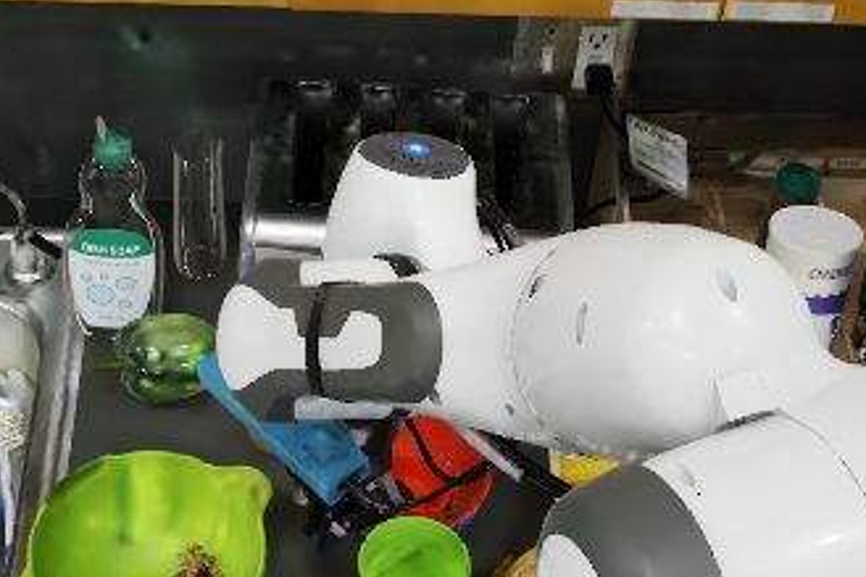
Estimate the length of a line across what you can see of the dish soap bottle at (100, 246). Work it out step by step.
Actual size ~ 8.9 cm
Opposite edges: (63, 246), (162, 246)
Size in the image = 162 - 63 = 99 px
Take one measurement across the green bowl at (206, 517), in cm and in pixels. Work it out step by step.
Actual size ~ 18.7 cm
Opposite edges: (26, 563), (265, 563)
Size in the image = 265 - 26 = 239 px
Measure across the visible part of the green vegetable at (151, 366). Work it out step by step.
Actual size ~ 7.5 cm
Opposite edges: (151, 316), (151, 399)
Size in the image = 399 - 316 = 83 px
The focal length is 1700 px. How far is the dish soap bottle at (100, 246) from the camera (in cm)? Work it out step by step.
Depth = focal length * actual size / size in the image = 1700 * 8.9 / 99 = 152.8 cm
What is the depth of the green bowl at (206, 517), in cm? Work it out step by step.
Depth = focal length * actual size / size in the image = 1700 * 18.7 / 239 = 133.0 cm
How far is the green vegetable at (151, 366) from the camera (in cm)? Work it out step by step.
Depth = focal length * actual size / size in the image = 1700 * 7.5 / 83 = 153.6 cm
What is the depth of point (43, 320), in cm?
161.9
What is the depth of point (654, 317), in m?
0.681
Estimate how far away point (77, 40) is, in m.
1.597
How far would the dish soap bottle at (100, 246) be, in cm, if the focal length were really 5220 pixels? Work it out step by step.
Depth = focal length * actual size / size in the image = 5220 * 8.9 / 99 = 469.3 cm
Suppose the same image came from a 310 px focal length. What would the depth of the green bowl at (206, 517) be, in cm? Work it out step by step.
Depth = focal length * actual size / size in the image = 310 * 18.7 / 239 = 24.3 cm
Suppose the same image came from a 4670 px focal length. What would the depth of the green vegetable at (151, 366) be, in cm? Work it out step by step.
Depth = focal length * actual size / size in the image = 4670 * 7.5 / 83 = 422.0 cm
